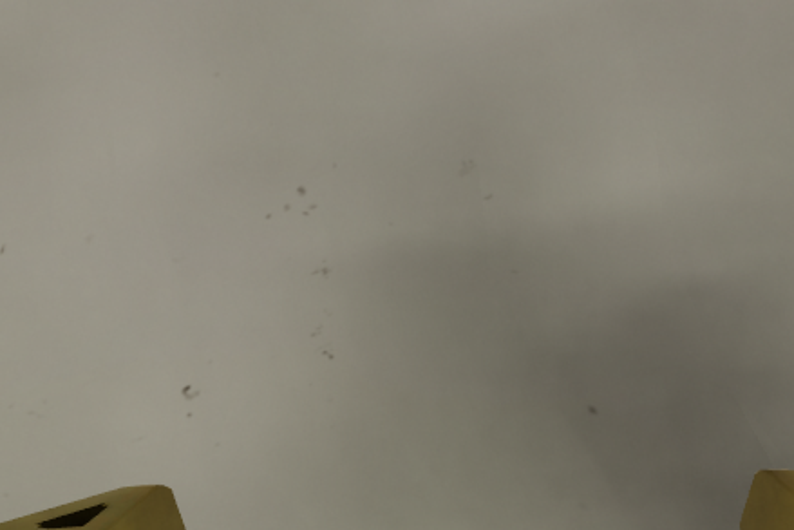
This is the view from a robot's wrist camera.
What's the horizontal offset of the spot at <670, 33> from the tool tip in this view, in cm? right by 6.8
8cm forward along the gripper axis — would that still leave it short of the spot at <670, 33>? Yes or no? Yes
